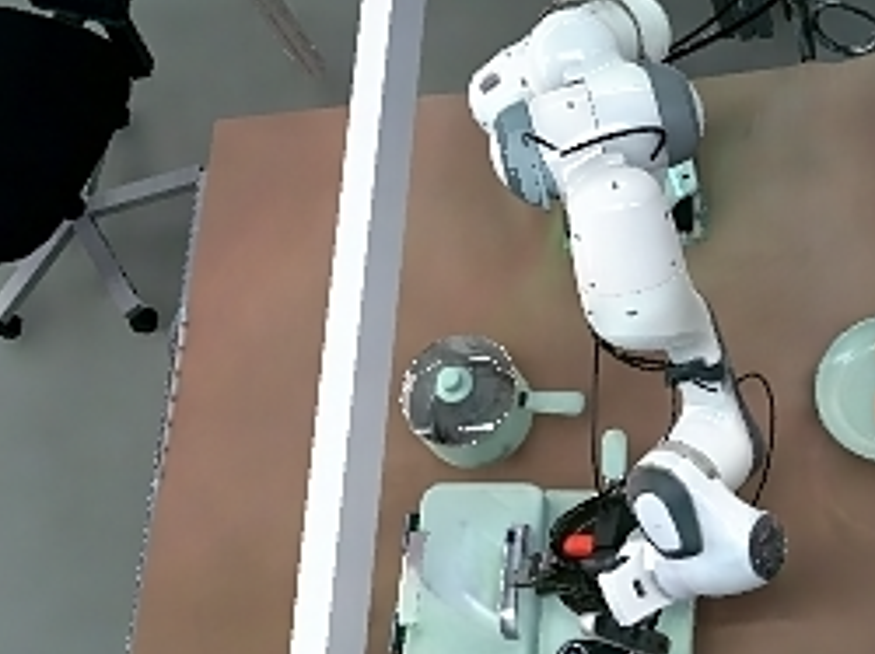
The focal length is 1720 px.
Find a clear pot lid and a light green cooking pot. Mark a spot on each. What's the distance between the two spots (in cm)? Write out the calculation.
Clear pot lid: pixel (477, 379), depth ≈ 223.0 cm
Light green cooking pot: pixel (512, 424), depth ≈ 224.5 cm
Difference in the image plane ≈ 7.5 cm
Depth difference = 224.5 - 223.0 = 1.5 cm
Straight-line distance = √(difference in the image plane² + depth difference²) = √(7.5² + 1.5²) = 7.6 cm
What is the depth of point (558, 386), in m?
2.313
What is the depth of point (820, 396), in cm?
216.5
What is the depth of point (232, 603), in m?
2.339
